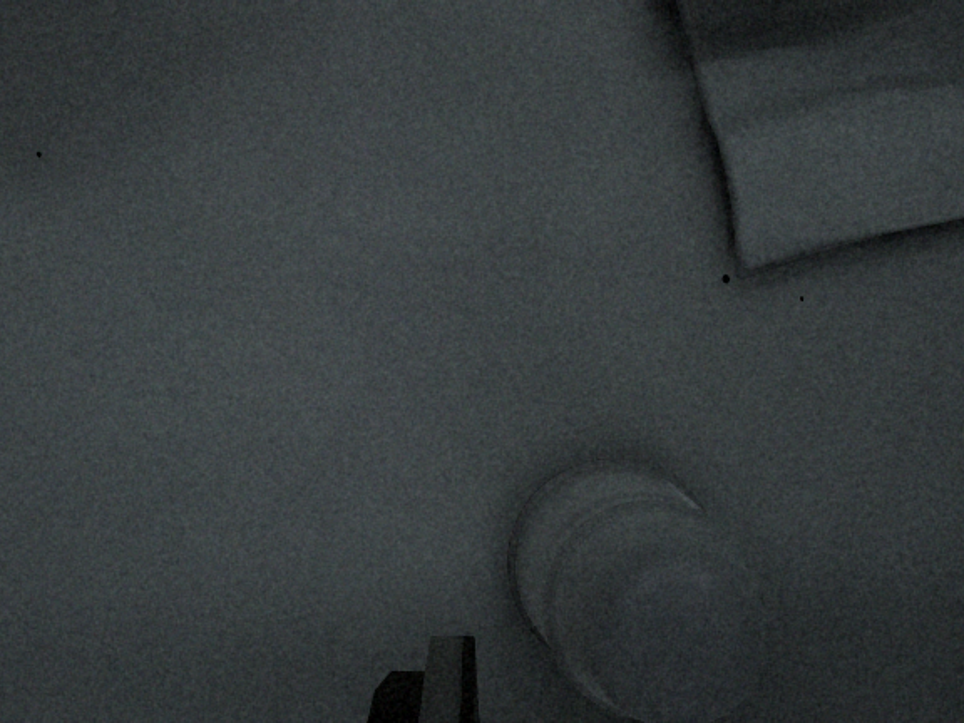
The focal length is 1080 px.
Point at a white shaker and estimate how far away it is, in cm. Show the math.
Pixel: (621, 543)
Edge pixels: (562, 669), (716, 521)
Apparent size = √((716 − 562)² + (669 − 521)²) = 214 px
True size ≈ 3.6 cm
Depth = focal length × true size ÷ apparent size = 1080 × 3.6 ÷ 214 = 18.2 cm
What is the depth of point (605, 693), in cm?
16.7
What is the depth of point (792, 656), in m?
0.230
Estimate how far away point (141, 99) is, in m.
0.242
